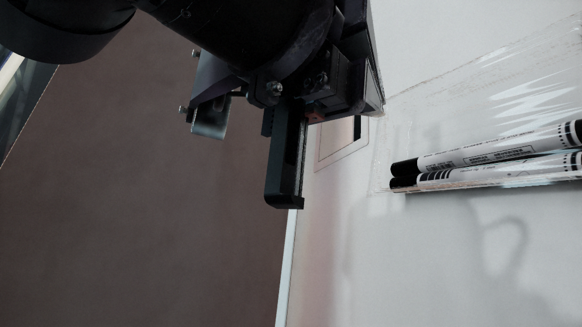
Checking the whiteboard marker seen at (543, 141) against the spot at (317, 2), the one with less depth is the spot at (317, 2).
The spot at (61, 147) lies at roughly 32.5 cm from the camera.
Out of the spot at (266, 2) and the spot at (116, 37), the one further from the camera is the spot at (116, 37).
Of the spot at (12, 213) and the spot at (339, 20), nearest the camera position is the spot at (339, 20).
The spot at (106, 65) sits 37.7 cm from the camera.
